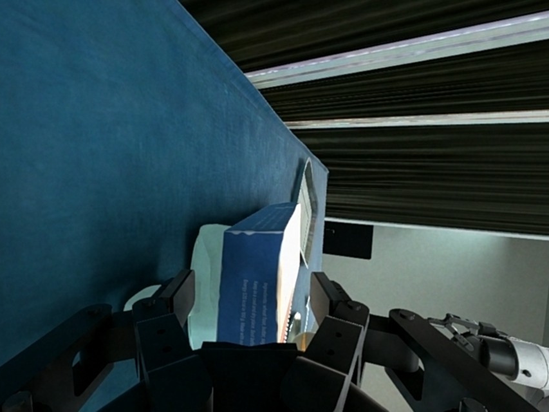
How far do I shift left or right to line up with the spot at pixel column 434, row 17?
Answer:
Right: 9.5 in
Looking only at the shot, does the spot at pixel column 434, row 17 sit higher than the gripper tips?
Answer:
Yes
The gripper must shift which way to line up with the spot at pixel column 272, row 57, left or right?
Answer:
Right
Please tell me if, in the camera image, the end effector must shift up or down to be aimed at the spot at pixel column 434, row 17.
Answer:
Up
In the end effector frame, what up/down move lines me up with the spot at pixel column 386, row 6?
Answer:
Up: 10.9 in
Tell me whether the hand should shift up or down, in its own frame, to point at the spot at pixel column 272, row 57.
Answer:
Up
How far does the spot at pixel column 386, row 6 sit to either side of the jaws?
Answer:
Right: 6.5 in
